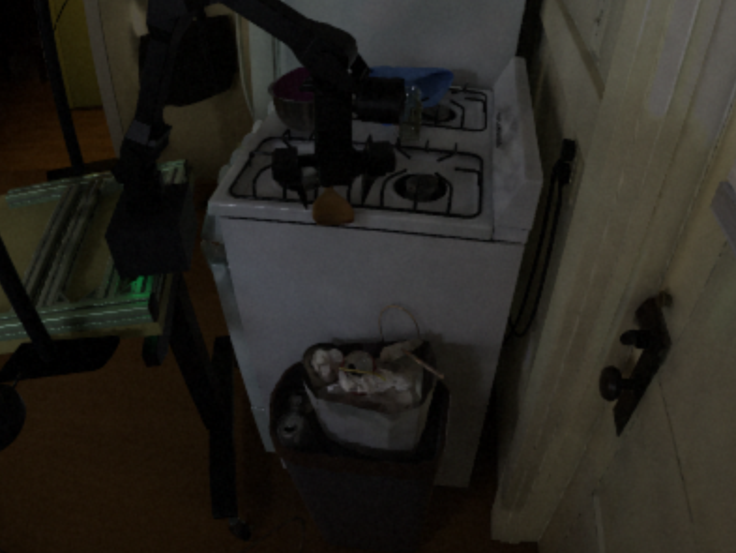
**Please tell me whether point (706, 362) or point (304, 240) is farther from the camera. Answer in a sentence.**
Point (304, 240), it's more distant.

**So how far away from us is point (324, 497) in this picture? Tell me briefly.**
Depth: 117.5 cm.

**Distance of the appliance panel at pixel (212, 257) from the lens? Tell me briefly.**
Roughly 109.9 cm from the viewpoint.

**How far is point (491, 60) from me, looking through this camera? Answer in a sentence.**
I'd estimate 138.5 cm.

